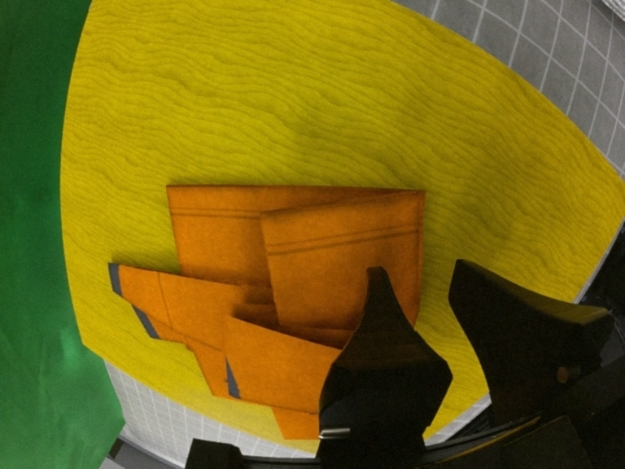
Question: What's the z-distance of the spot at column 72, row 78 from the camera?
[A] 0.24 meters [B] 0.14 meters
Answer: B

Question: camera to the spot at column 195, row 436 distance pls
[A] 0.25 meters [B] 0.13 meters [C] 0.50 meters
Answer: C

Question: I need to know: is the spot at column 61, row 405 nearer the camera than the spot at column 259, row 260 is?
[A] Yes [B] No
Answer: B

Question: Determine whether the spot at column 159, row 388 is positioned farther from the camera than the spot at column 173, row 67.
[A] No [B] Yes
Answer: B

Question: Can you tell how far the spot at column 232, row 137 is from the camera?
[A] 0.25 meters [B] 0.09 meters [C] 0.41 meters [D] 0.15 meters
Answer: D

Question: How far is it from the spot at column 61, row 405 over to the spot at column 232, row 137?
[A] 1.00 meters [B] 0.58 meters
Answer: B

